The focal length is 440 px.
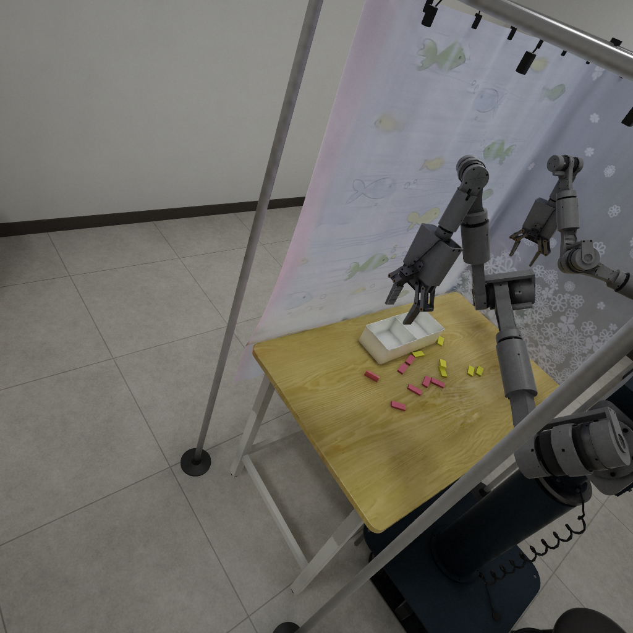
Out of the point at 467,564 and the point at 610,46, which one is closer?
the point at 610,46

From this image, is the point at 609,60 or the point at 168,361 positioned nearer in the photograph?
the point at 609,60

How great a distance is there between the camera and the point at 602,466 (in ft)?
2.35

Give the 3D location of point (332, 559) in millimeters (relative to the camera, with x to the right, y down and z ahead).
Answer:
(62, 921, 1684)

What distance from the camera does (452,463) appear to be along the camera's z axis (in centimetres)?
124.0

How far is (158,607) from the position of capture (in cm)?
141.3

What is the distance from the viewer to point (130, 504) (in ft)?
5.27

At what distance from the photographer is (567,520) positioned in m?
2.15

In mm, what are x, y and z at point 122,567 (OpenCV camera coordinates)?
(-638, 824, 1459)

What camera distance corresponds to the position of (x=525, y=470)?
79.4 centimetres

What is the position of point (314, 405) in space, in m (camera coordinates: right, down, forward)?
(-0.006, 0.247, 1.239)

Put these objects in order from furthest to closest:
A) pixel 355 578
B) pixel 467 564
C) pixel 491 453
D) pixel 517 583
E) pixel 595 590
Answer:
pixel 595 590
pixel 517 583
pixel 467 564
pixel 355 578
pixel 491 453

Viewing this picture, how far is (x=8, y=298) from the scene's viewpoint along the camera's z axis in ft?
6.83

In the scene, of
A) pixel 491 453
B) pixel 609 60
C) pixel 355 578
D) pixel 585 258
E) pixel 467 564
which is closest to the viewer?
pixel 609 60

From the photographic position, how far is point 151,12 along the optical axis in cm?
206.8

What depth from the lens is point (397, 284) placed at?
1.00m

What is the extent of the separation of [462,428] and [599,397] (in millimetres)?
627

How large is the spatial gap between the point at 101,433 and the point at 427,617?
1.34 meters

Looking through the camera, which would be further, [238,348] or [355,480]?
[238,348]

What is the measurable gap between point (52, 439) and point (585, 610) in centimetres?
189.6

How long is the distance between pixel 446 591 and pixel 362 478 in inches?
27.46

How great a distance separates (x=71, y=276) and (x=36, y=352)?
0.52 meters

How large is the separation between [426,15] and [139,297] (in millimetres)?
2044
